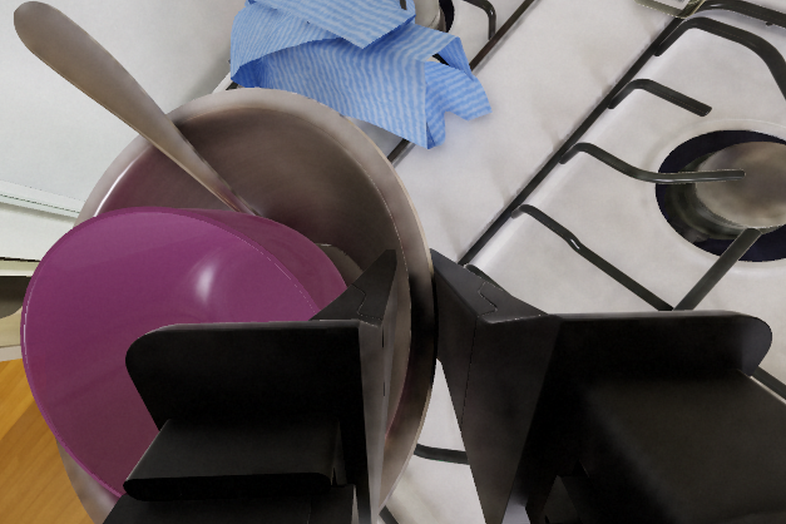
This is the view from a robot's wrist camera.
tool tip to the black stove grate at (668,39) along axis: 150 millimeters.
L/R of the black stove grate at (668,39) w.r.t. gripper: Right.
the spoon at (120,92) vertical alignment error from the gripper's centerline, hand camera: 60 millimeters up.
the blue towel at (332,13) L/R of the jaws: Left.
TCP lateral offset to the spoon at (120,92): 113 millimeters left.
